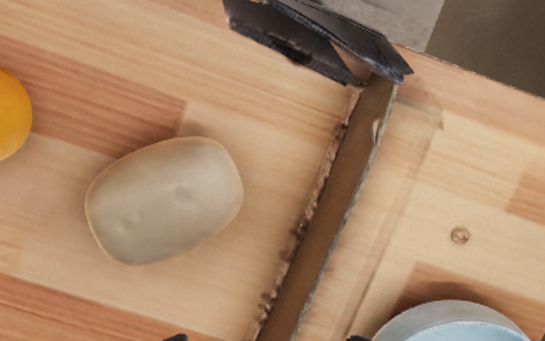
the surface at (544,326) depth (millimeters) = 310
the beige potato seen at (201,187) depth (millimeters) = 240
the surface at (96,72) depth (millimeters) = 262
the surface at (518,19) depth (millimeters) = 604
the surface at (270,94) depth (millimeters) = 270
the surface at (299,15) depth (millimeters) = 238
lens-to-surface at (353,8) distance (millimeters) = 789
